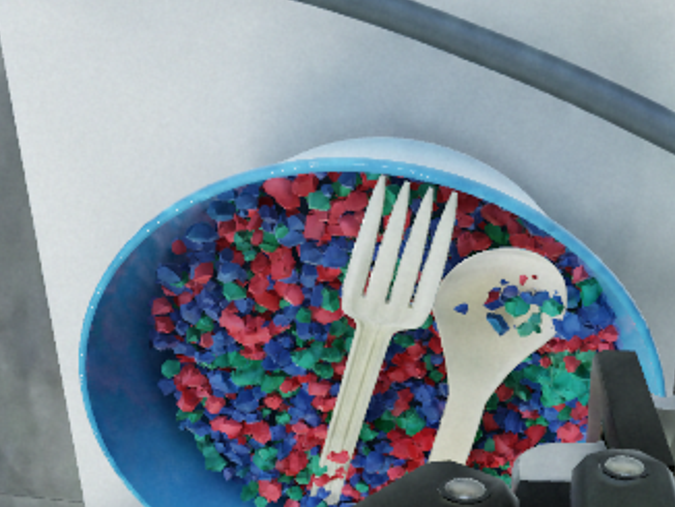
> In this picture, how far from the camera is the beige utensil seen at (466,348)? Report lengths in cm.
Approximately 33.7 centimetres.
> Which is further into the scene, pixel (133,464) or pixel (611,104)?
Pixel (133,464).
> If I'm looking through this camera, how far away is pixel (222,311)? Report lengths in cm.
Approximately 34.7 centimetres.
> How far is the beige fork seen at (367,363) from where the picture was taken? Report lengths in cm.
Approximately 33.2 centimetres.
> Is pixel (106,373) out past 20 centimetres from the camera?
Yes.
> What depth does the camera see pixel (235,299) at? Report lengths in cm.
Approximately 33.9 centimetres.
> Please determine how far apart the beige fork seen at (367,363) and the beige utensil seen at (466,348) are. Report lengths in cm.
Approximately 3.2 centimetres.
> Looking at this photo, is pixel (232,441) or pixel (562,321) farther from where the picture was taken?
Pixel (232,441).
